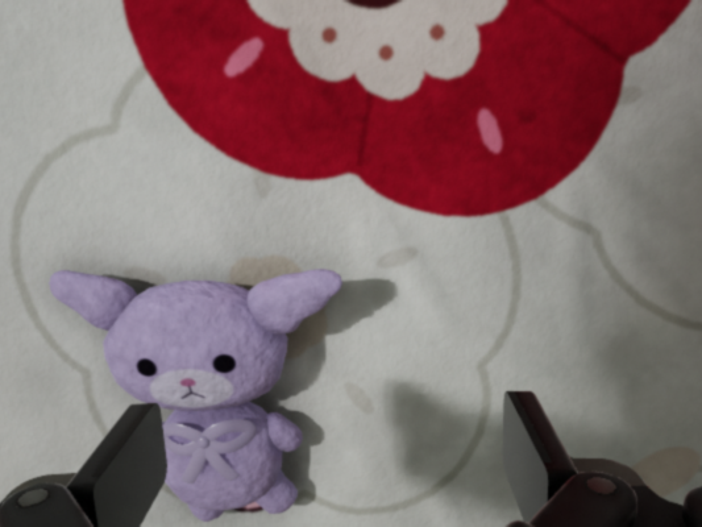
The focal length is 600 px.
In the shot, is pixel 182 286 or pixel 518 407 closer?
pixel 518 407

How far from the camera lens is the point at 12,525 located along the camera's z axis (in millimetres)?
102

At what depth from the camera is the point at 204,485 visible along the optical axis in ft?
0.807

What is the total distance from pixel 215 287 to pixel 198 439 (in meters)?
0.061

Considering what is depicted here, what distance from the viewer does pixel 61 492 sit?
0.110 meters

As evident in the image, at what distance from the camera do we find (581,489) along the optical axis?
0.105 m

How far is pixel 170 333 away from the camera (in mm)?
223

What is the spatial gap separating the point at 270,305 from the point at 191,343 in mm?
32

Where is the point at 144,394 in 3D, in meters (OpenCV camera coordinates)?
(-0.079, 0.050, 0.232)

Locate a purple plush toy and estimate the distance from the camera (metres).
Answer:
(214, 368), 0.225 metres

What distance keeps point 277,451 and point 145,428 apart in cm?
11.7

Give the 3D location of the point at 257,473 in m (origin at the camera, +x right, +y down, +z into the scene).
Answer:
(-0.038, 0.086, 0.247)

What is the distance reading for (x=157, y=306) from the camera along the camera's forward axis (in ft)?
0.736

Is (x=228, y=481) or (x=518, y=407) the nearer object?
(x=518, y=407)

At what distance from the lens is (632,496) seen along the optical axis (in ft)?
0.338

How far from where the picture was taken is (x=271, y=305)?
0.732ft

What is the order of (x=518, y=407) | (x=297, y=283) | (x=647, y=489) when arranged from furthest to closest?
(x=297, y=283)
(x=518, y=407)
(x=647, y=489)
